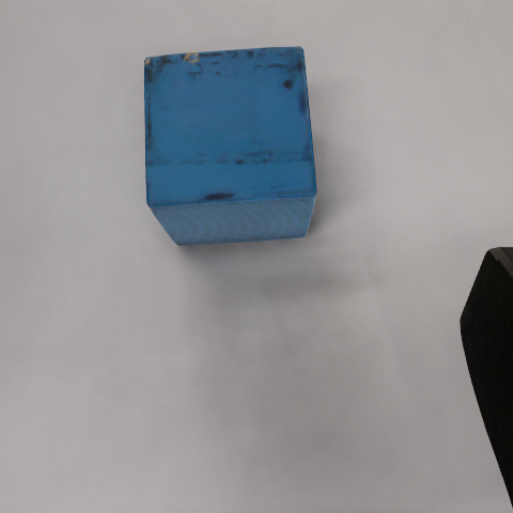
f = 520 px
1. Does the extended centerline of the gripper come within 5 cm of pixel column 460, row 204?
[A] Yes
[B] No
[B]
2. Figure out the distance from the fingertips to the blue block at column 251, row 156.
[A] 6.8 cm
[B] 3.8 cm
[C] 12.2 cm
[A]
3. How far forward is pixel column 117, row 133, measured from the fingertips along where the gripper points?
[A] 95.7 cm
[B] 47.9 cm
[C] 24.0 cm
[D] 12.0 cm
[D]
